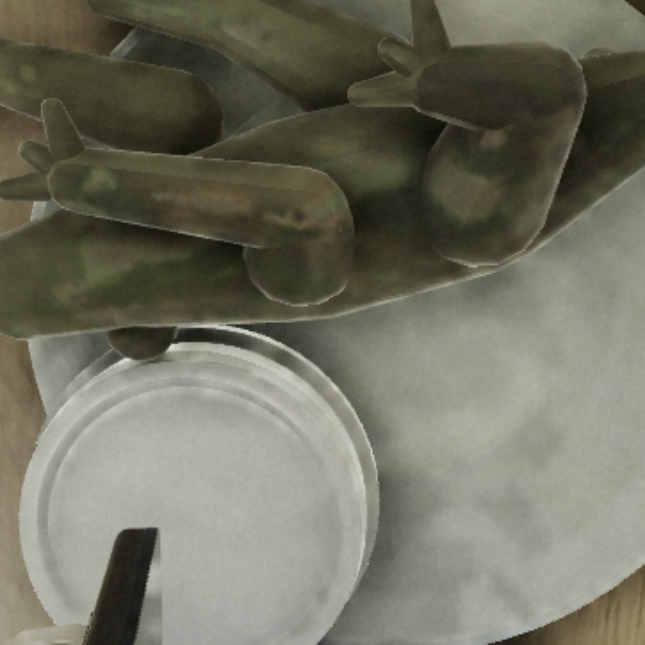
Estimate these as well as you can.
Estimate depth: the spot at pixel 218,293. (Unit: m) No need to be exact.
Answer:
0.19 meters
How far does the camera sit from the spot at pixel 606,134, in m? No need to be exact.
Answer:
0.18 meters
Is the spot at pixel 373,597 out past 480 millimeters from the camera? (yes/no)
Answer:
no
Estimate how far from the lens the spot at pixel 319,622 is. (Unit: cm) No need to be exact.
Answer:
22 centimeters
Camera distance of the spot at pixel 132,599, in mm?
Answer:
126 millimeters
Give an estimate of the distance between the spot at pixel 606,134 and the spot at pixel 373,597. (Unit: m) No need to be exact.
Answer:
0.13 meters
